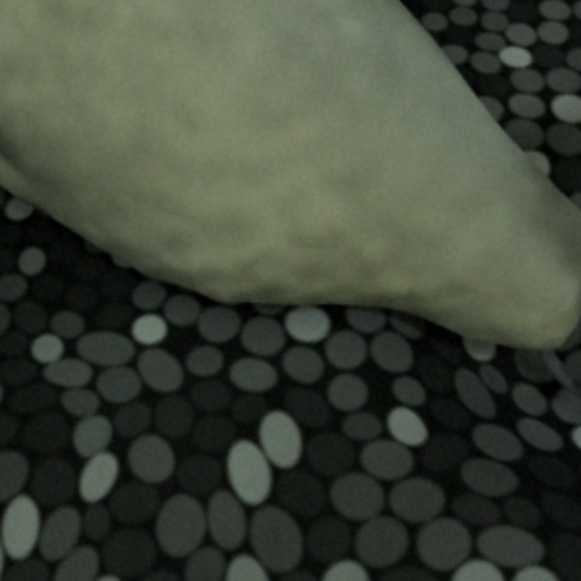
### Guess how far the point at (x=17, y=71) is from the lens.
Its depth is about 27.1 centimeters.

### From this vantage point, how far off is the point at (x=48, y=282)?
Somewhere near 31.1 centimeters.

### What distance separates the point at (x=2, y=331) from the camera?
Close to 30.2 centimeters.

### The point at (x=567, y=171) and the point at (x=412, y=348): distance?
About 9.1 centimeters, straight-line.

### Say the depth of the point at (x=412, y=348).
30.3 centimeters from the camera.

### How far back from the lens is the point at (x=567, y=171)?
Depth: 33.7 centimeters.

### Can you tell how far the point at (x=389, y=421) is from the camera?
28.5 centimeters or so.

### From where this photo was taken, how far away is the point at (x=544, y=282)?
Around 26.8 centimeters.

